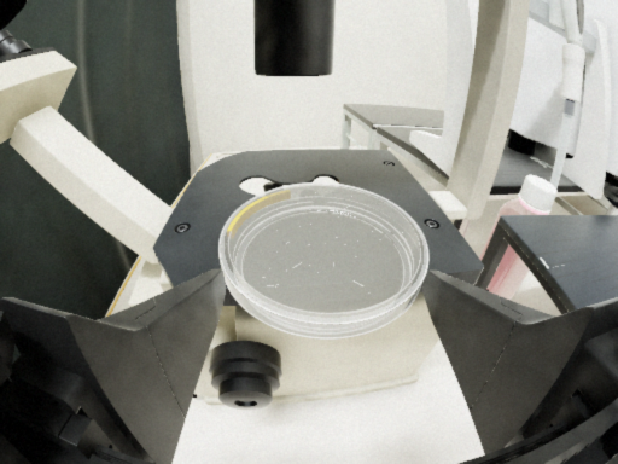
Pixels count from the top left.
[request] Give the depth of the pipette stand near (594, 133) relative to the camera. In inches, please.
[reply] 9.4 inches.
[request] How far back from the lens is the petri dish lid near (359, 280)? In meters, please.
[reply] 0.103 meters.
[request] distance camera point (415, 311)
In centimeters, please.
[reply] 16.2 centimeters.
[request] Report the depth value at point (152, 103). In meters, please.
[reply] 0.500 meters.
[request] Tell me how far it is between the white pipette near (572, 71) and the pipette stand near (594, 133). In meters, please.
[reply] 0.149 meters.
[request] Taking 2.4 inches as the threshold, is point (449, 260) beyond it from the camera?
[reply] Yep.
